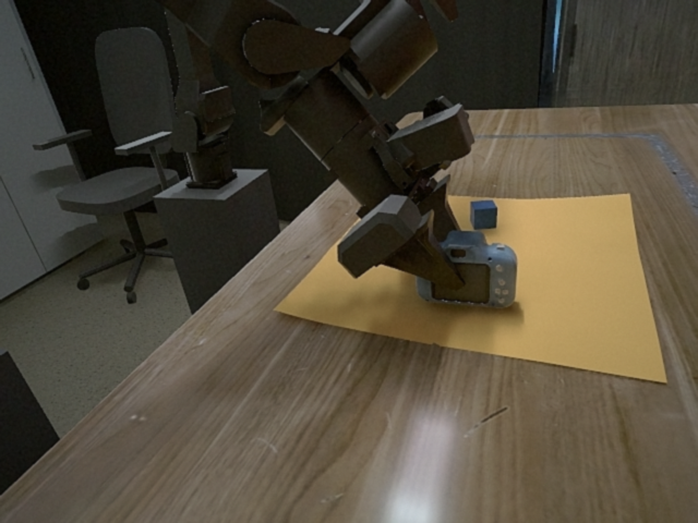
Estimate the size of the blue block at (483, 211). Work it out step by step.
True span ≈ 3.2 cm
Opposite edges: (483, 200), (483, 228)
Apparent span = 228 - 200 = 28 px
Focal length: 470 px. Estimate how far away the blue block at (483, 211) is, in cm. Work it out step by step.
Depth = focal length × true span / apparent span = 470 × 3.2 / 28 = 53.7 cm
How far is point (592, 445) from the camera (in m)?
0.274
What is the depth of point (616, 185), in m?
0.598
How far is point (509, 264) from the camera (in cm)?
37.0
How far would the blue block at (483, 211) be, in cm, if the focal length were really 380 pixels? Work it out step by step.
Depth = focal length × true span / apparent span = 380 × 3.2 / 28 = 43.4 cm
